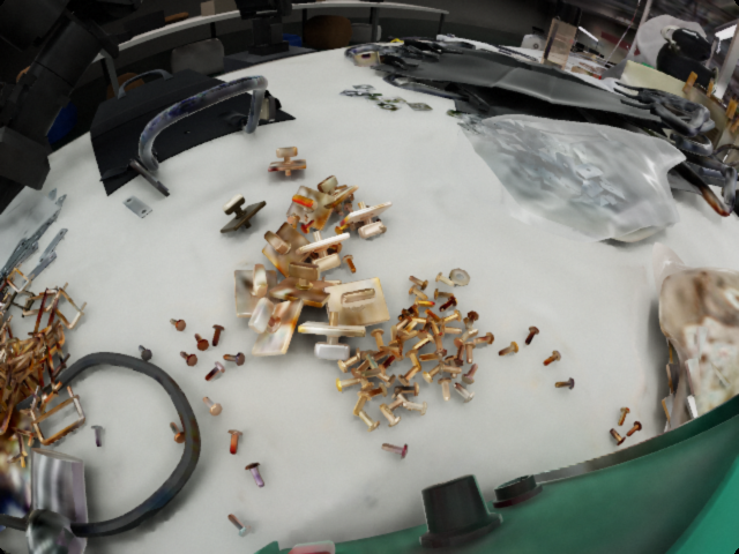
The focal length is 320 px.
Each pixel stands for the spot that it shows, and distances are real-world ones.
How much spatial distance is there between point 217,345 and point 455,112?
12.33 inches

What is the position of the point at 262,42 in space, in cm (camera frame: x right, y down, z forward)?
(-19.8, -43.7, 45.0)

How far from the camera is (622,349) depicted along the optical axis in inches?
5.20

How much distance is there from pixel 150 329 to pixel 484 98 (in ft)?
1.398

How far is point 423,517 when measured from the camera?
0.086 m

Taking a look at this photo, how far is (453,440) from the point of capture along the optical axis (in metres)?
0.105

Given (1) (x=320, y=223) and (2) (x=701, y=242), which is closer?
(1) (x=320, y=223)

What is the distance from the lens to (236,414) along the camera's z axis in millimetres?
104

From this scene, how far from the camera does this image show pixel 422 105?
30.0 centimetres

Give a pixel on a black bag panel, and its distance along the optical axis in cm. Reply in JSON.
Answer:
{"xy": [149, 117], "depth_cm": 27.4}

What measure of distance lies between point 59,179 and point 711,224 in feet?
2.694

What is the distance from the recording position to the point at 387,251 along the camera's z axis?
0.163 metres

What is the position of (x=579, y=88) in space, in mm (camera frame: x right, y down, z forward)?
(334, -301, 362)

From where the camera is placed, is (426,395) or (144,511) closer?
(144,511)

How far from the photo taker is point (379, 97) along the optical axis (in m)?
0.305

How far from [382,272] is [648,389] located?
0.532 feet

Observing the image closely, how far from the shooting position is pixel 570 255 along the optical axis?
0.174 meters

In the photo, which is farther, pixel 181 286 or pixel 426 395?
pixel 181 286
